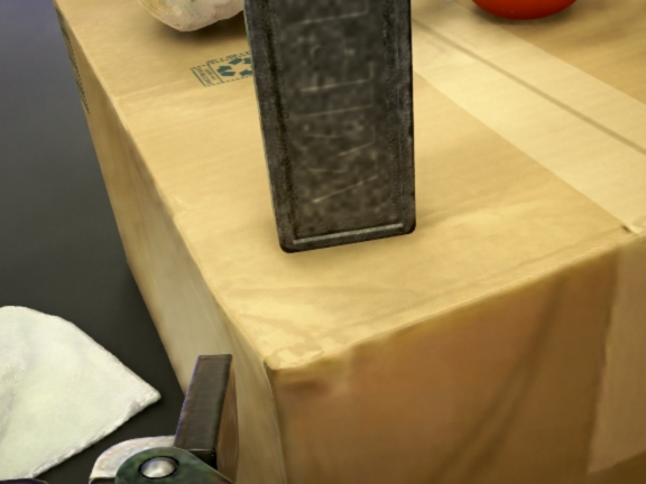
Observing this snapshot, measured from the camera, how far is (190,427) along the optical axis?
0.124 m

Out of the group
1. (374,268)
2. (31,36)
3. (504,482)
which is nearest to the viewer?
(374,268)

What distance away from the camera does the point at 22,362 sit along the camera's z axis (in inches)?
25.01

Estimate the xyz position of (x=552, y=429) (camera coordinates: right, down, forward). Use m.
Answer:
(0.090, 0.074, 0.320)

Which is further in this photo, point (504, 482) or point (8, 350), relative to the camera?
point (8, 350)

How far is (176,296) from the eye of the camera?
16.37 inches

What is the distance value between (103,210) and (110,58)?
0.390 metres

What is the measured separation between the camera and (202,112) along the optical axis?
0.396 m

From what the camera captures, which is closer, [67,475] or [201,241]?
[201,241]

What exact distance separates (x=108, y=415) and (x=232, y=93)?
0.956ft

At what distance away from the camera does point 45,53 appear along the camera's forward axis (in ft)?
4.043

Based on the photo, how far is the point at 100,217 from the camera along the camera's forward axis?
82.4cm

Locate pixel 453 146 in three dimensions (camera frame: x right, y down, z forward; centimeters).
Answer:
(5.5, -4.1, 34.4)

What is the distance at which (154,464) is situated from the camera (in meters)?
0.109

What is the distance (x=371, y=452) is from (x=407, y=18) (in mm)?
145

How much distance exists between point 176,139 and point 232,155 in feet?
0.115

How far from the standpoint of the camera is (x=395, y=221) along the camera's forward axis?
0.291 m

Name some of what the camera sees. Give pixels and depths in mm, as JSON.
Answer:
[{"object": "grey block", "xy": [361, 147], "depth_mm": 272}]
